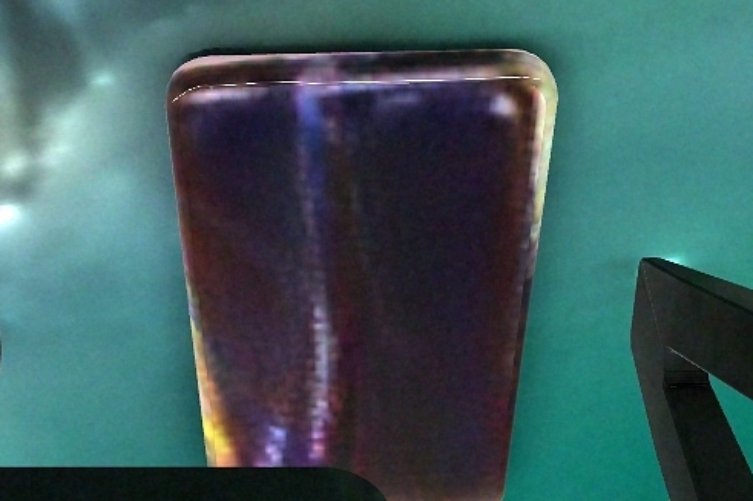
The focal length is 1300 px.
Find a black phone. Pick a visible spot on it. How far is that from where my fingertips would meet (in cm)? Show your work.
Where the fingertips would meet: at (314, 307), depth: about 18.2 cm
Black phone: at (373, 176), depth: about 24.2 cm
Forward = object depth - fingertip depth = 24.2 - 18.2 = 6.0 cm
Right of the fingertips: about 1.3 cm
Down from the fingertips: about -1.3 cm
Total distance = sqrt(forward^2 + right^2 + down^2) = sqrt(6.0^2 + 1.3^2 + (-1.3)^2) = 6.3 cm
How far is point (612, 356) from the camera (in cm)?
28.9
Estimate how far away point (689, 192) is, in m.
0.256
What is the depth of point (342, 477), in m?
0.100
